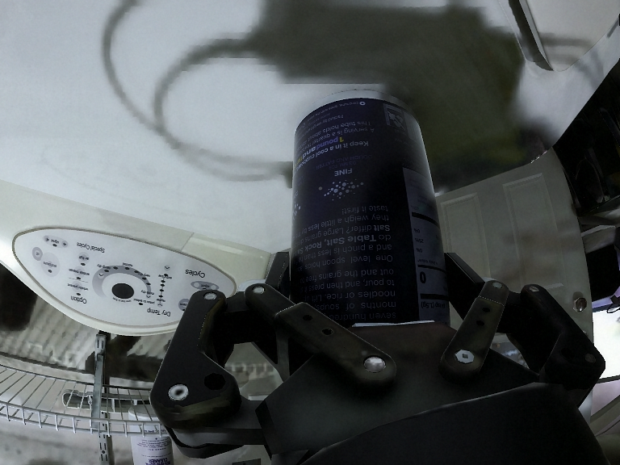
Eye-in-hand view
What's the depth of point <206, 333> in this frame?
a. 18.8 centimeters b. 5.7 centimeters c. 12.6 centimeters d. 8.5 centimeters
d. 8.5 centimeters
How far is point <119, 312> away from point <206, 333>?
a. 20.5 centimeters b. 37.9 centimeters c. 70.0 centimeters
b. 37.9 centimeters
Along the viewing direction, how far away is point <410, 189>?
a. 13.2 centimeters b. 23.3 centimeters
a. 13.2 centimeters
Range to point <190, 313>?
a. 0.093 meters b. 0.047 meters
a. 0.093 meters
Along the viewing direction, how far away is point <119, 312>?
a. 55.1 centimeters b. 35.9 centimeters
b. 35.9 centimeters
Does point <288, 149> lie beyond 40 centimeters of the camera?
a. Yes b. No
b. No
